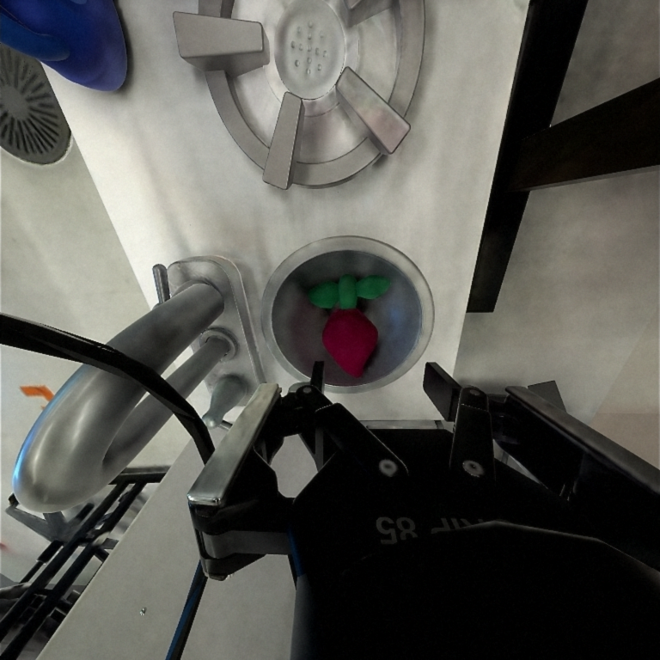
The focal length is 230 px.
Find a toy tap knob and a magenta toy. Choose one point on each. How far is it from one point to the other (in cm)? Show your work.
Toy tap knob: at (221, 395), depth ≈ 20.9 cm
Magenta toy: at (362, 336), depth ≈ 22.9 cm
Offset in the image plane ≈ 14.4 cm
Depth offset = 22.9 - 20.9 = 2.0 cm
Total distance = √(offset in the image plane² + depth offset²) = √(14.4² + 2.0²) = 14.5 cm
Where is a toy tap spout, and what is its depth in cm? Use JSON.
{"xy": [106, 420], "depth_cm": 6.9}
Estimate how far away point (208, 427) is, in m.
0.19
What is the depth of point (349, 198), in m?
0.17
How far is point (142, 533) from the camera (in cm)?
18.6
